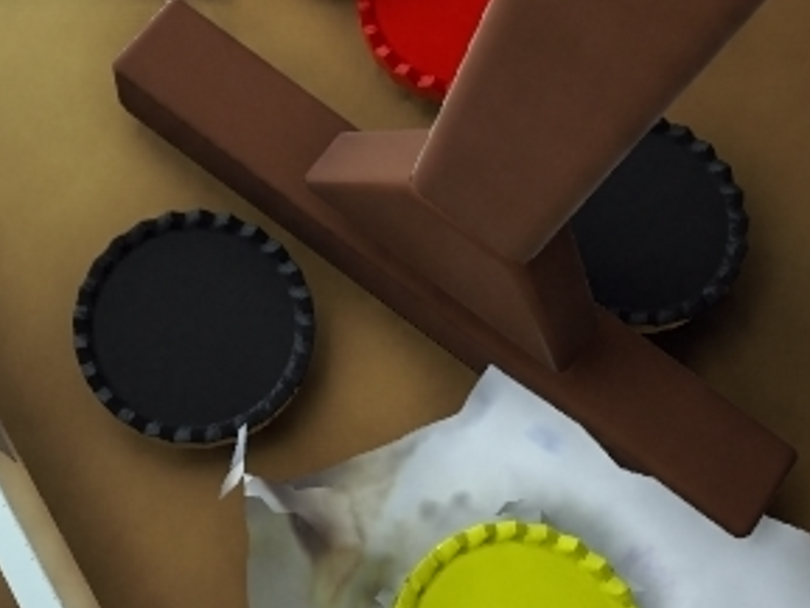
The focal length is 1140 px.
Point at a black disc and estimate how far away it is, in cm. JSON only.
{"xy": [222, 298], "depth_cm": 15.2}
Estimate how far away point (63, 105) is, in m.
0.16
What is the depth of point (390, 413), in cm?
15.4
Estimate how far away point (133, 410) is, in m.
0.15
